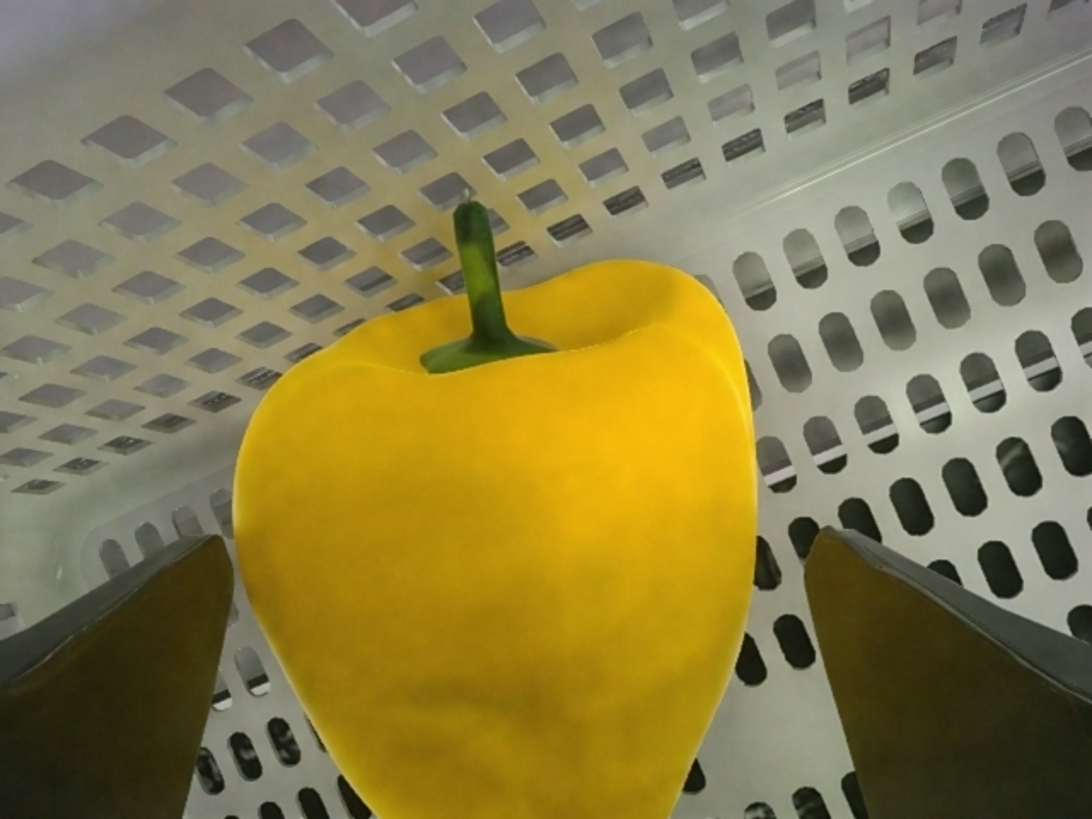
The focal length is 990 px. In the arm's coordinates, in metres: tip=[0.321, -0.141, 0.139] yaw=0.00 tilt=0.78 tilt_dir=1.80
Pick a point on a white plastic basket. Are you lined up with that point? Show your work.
White plastic basket: pixel (55, 65)
Where the gripper would land if lowered vertically: (577, 470)
Offset right in the picture: about -0.032 m
Offset up in the picture: about 0.054 m
Picture right, in the arm's axes = (cos(yaw), sin(yaw)) = (cos(0.00), sin(0.00)) = (1.000, 0.000)
Picture up, in the arm's axes = (-sin(yaw), cos(yaw)) = (0.000, 1.000)
Move = offset right * picture right + offset up * picture up = -0.032 * (1.000, 0.000) + 0.054 * (0.000, 1.000) = (-0.032, 0.054) m
New position = tip + move = (0.321, -0.141) + (-0.032, 0.054) = (0.289, -0.087) m
Distance to move = sqrt((-0.032)^2 + 0.054^2) = 0.063 m
Lined up (within 0.02 m)? 0.063 >= 0.02, so no
